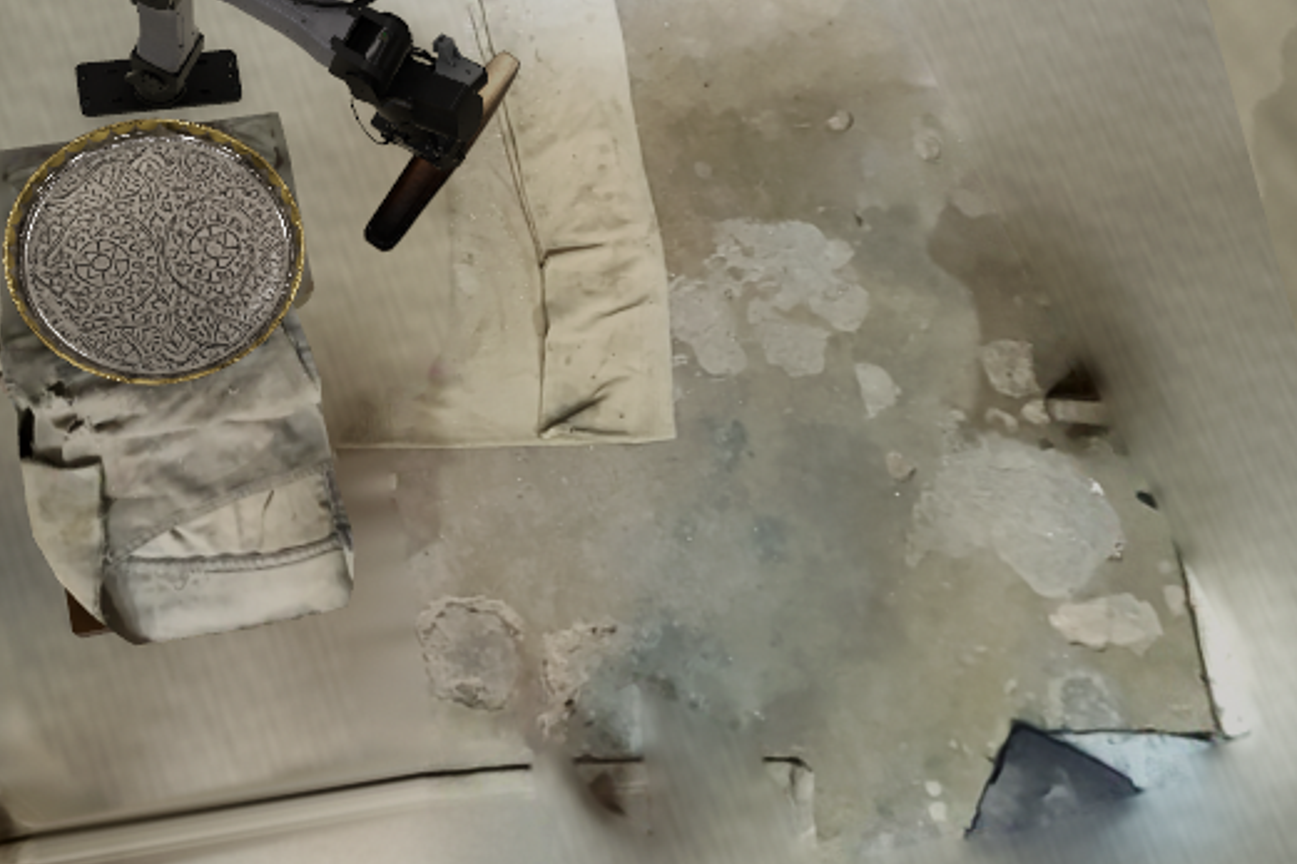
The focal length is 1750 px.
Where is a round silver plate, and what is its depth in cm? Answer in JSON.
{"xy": [210, 232], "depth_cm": 191.5}
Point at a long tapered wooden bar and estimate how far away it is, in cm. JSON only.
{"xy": [384, 225], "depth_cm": 206.6}
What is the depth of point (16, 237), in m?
1.867
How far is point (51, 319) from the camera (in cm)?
185.2
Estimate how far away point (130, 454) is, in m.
1.846
